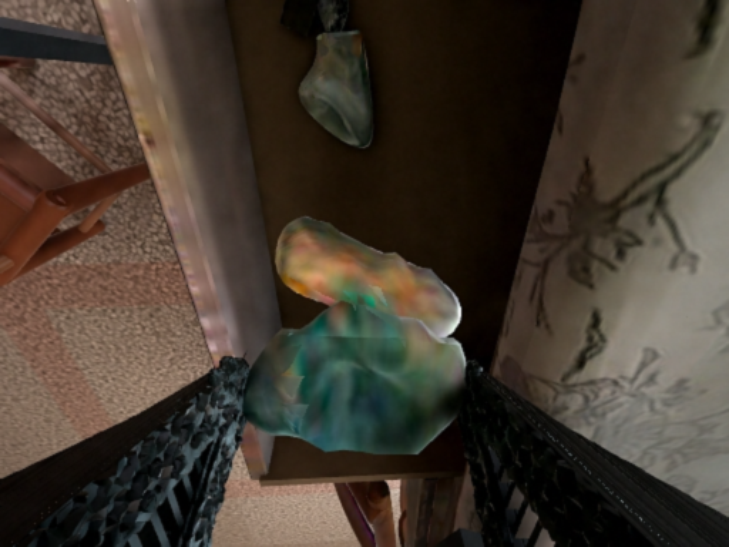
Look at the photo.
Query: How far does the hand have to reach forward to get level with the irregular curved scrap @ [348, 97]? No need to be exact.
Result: 24 centimetres
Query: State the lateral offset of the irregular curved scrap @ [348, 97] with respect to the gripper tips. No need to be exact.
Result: left: 1 centimetre
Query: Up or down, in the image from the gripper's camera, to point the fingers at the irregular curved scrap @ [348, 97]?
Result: up
